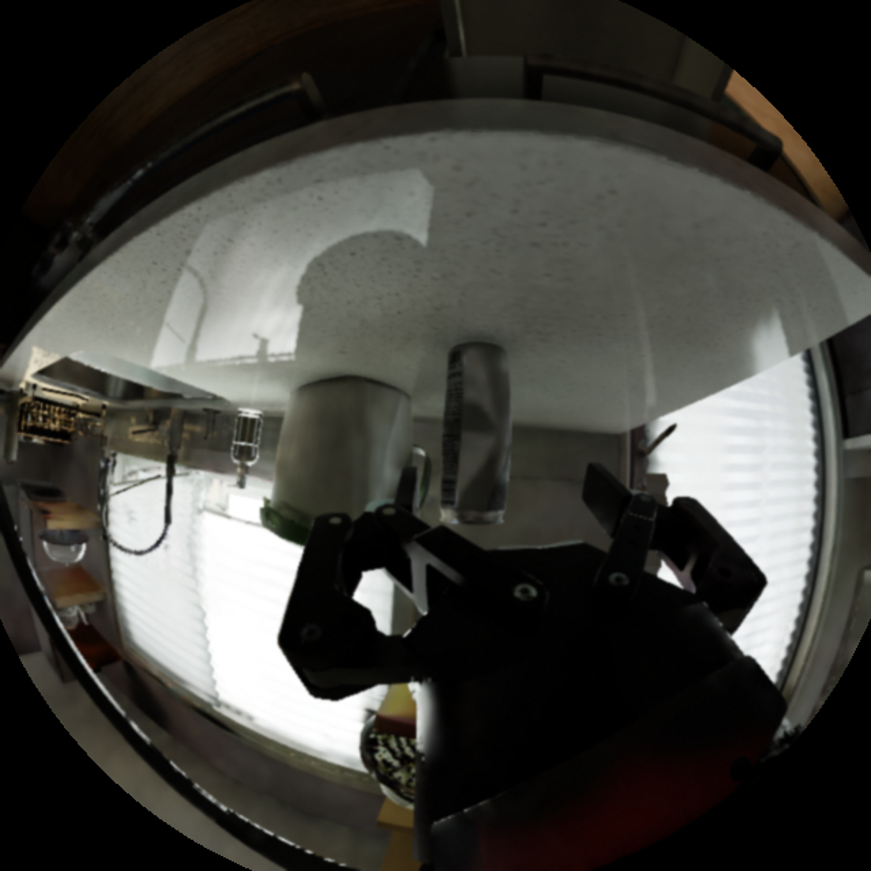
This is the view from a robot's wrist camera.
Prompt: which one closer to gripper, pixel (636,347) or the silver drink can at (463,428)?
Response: The silver drink can at (463,428)

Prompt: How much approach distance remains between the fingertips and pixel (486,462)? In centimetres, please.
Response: ~8.0 centimeters

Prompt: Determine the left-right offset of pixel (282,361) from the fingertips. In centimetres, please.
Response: Left 22.1 centimeters

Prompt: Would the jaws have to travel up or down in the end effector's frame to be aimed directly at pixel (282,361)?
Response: Up

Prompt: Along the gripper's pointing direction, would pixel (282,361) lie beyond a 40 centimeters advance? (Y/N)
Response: N

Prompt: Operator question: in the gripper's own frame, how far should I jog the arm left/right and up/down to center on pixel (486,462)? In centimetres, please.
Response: Right 0.5 centimeters, down 3.0 centimeters

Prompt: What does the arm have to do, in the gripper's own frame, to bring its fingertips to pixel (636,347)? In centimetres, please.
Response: Right 14.1 centimeters, up 6.7 centimeters, forward 10.2 centimeters

